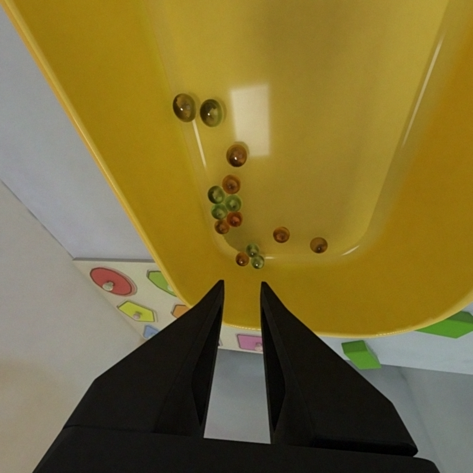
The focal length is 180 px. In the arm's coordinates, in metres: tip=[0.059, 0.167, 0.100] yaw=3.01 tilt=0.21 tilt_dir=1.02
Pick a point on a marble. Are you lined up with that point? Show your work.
Marble: at (213, 111)
Where the gripper would land: (249, 237)
Gap right in the image ≈ -0.021 m
Gap up in the image ≈ 0.091 m
Image right, in the arm's axes = (cos(yaw), sin(yaw)) = (cos(3.01), sin(3.01)) = (-0.991, 0.131)
Image up, in the arm's axes = (-sin(yaw), cos(yaw)) = (-0.131, -0.991)
Move = gap right * image right + gap up * image up = -0.021 * (-0.991, 0.131) + 0.091 * (-0.131, -0.991) = (0.009, -0.093) m
Goal = tip + move = (0.059, 0.167) + (0.009, -0.093) = (0.068, 0.074) m
Distance to move = sqrt(0.009^2 + (-0.093)^2) = 0.093 m
Lined up (within 0.02 m)? 0.093 >= 0.02, so no
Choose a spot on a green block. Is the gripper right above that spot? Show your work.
Green block: at (366, 356)
Where the gripper would land: (249, 237)
Gap right in the image ≈ 0.164 m
Gap up in the image ≈ -0.171 m
Image right, in the arm's axes = (cos(yaw), sin(yaw)) = (cos(3.01), sin(3.01)) = (-0.991, 0.131)
Image up, in the arm's axes = (-sin(yaw), cos(yaw)) = (-0.131, -0.991)
Move = gap right * image right + gap up * image up = 0.164 * (-0.991, 0.131) + (-0.171) * (-0.131, -0.991) = (-0.140, 0.191) m
Goal = tip + move = (0.059, 0.167) + (-0.140, 0.191) = (-0.081, 0.358) m
Distance to move = sqrt((-0.140)^2 + 0.191^2) = 0.237 m
Lined up (within 0.02 m)? 0.237 >= 0.02, so no
